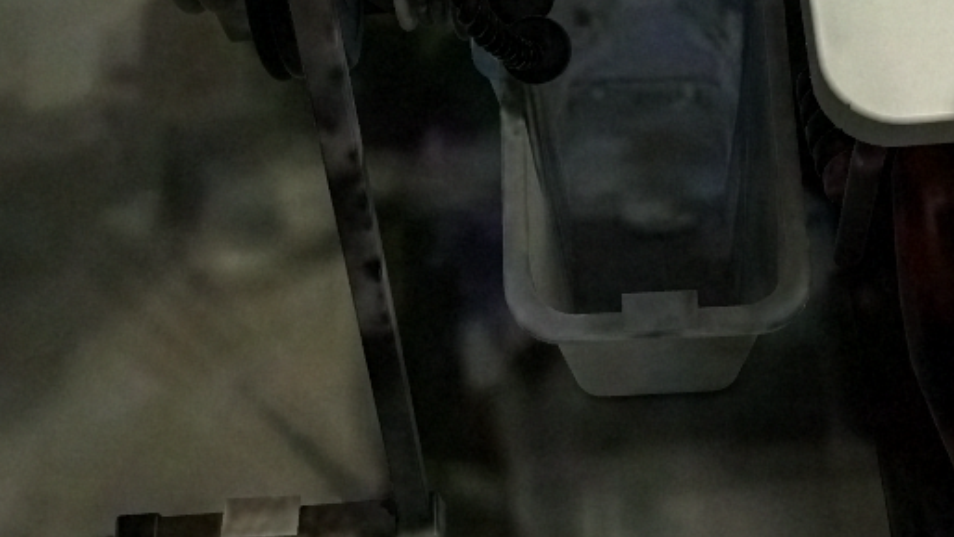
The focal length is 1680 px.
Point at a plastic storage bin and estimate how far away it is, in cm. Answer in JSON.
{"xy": [661, 246], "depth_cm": 186.1}
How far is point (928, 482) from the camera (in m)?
1.729
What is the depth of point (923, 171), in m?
1.568
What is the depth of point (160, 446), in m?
1.787
